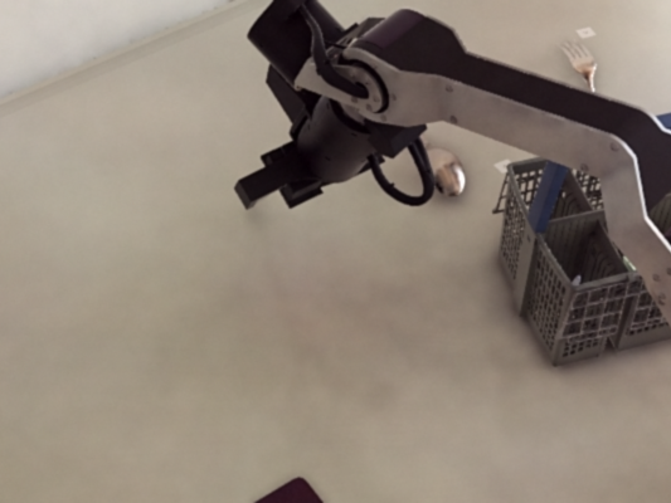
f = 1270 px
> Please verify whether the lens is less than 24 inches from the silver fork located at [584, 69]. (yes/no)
no
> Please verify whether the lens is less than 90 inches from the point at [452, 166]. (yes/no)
yes
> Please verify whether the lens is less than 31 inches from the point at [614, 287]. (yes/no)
no
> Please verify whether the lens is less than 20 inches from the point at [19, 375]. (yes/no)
no
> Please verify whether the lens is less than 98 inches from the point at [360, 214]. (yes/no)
yes
